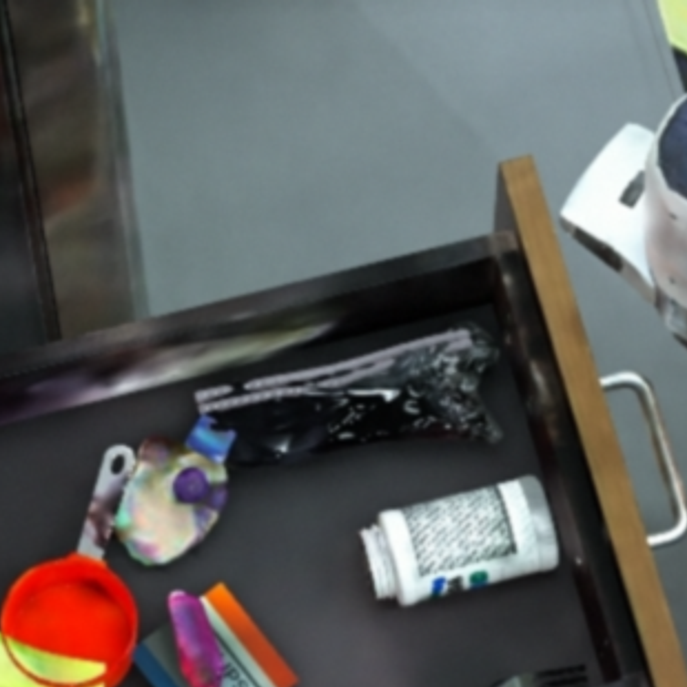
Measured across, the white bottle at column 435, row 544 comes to 0.05 meters.
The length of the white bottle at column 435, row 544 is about 0.11 meters.
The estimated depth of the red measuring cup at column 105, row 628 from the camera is 3.10 meters.
